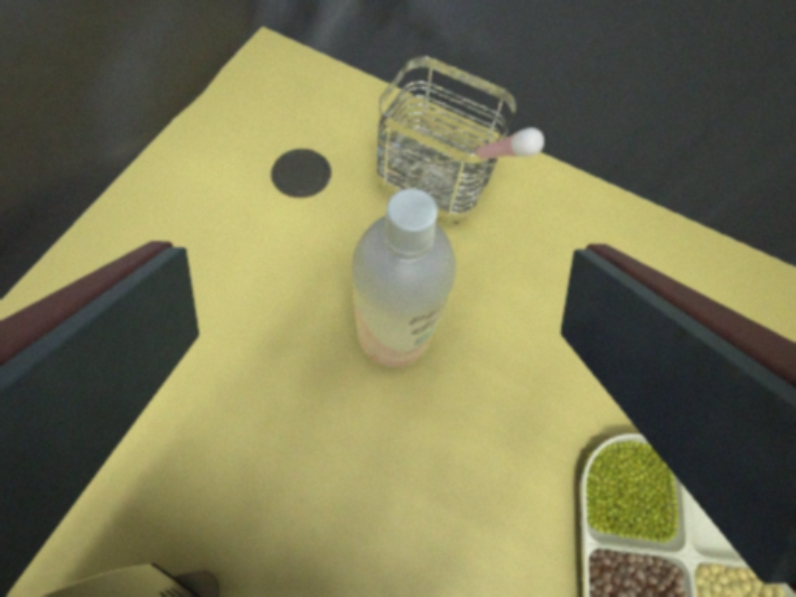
axial distance tip to the silver wire basket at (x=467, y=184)	0.379 metres
the utensil at (x=534, y=139) left/right of gripper	Right
wrist-cam fingertip alignment to the bottle at (x=392, y=294)	Right by 0.008 metres, then down by 0.064 metres
forward gap from the jaw tips along the approach axis to the bottle at (x=392, y=294)	0.147 metres
TCP proximity winner the surface at (x=418, y=436) vs the surface at (x=478, y=170)	The surface at (x=418, y=436)
the silver wire basket L/R of the fingertips	Right
